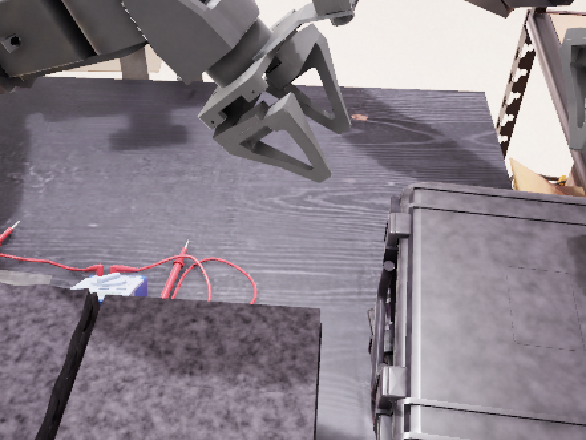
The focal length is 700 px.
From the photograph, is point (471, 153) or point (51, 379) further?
point (471, 153)

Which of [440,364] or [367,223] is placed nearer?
[440,364]

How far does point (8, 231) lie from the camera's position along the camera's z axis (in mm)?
878

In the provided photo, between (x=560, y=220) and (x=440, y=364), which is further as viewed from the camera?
(x=560, y=220)

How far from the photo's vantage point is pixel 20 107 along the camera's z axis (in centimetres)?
108.0

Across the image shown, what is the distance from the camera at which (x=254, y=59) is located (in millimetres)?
490

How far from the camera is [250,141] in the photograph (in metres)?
0.512

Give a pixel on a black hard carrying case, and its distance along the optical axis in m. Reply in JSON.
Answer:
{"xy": [516, 380], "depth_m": 0.461}

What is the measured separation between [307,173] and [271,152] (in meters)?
0.032

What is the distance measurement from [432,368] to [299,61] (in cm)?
23.6

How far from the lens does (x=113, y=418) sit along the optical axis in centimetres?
52.4

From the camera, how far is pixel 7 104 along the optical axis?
3.556ft

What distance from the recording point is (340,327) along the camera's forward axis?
31.23 inches

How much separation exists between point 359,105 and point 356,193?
8.09 inches

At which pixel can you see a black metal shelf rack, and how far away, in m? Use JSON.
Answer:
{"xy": [529, 55], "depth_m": 1.215}

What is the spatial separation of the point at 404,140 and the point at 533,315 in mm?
571

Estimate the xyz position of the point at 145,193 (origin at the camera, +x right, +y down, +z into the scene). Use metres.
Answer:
(-0.198, -0.036, 0.946)

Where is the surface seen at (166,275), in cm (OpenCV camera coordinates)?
(-15.1, 6.7, 84.4)

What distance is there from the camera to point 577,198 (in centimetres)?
58.9
